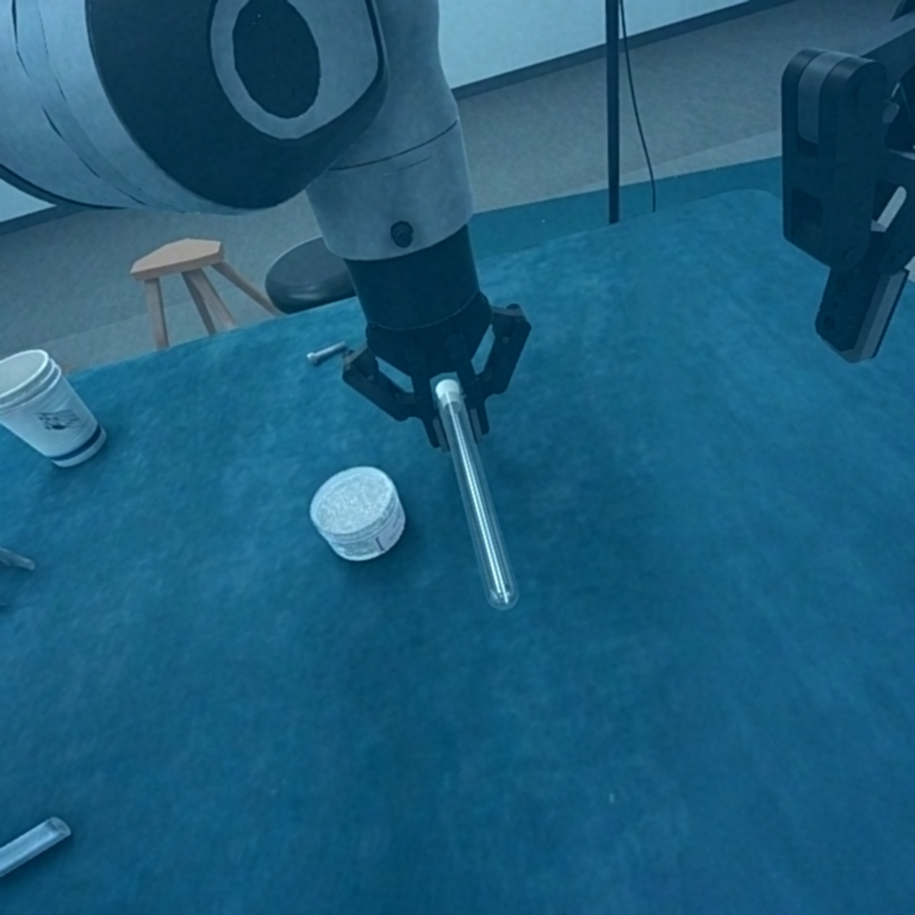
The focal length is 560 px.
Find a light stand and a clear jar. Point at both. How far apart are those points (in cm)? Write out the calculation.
Light stand: at (615, 204), depth ≈ 97.1 cm
Clear jar: at (390, 530), depth ≈ 39.3 cm
Difference in the image plane ≈ 59.0 cm
Depth difference = 97.1 − 39.3 = 57.8 cm
Straight-line distance = √(difference in the image plane² + depth difference²) = √(59.0² + 57.8²) = 82.6 cm
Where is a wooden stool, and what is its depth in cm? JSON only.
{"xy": [181, 261], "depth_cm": 168.8}
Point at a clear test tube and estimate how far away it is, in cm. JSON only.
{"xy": [497, 590], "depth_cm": 32.7}
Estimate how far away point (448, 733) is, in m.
0.310
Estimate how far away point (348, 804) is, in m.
0.296
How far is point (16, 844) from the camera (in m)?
0.304
